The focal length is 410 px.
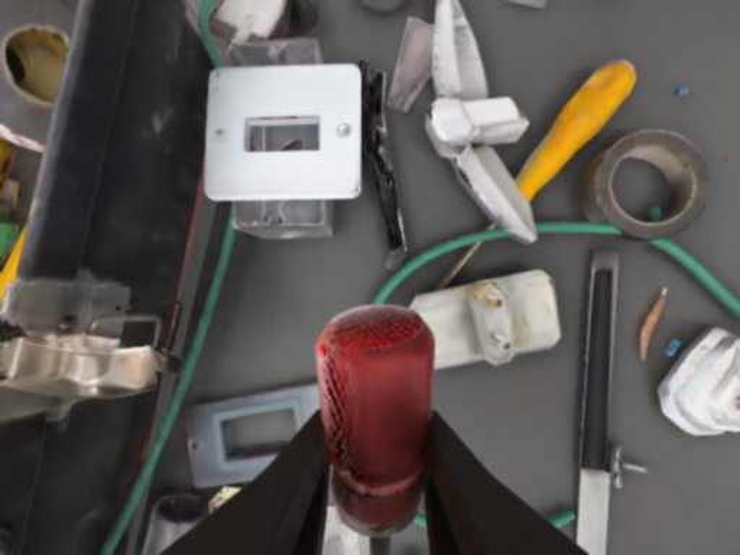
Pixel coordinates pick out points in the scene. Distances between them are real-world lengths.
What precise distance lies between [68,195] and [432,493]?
0.14m

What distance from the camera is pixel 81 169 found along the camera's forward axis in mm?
138

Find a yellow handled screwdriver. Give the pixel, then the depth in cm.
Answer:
(596, 93), 21.5 cm

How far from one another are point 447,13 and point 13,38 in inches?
8.64

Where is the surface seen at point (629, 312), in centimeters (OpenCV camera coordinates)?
(14.4, 2.0, 23.0)

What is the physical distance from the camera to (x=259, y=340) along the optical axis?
9.60 inches

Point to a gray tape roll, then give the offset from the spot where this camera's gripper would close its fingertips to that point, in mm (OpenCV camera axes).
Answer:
(687, 165), offset (161, -97, 104)

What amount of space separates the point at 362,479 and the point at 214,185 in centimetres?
15.7

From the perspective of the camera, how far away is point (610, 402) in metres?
0.23

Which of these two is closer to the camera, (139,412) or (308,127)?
(139,412)

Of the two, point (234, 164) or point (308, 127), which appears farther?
point (308, 127)

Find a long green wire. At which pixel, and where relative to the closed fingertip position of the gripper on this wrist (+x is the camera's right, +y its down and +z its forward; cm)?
(129, 508), offset (-11.6, 7.0, 8.7)

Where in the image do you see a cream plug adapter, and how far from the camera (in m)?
(464,318), 0.215 m

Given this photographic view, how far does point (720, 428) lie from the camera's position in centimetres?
20.2

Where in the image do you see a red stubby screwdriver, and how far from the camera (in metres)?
(392, 435), 0.087 metres

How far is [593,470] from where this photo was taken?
0.22 m

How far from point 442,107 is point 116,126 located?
0.478ft

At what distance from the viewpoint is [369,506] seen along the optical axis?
0.318ft

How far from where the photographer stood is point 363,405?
84 millimetres

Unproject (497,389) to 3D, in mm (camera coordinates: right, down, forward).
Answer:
(72, 63, 232)

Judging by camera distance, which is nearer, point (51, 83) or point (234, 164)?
point (234, 164)

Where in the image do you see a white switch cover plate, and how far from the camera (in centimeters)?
[275, 97], 20.0 centimeters

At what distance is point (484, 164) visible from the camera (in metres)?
0.22
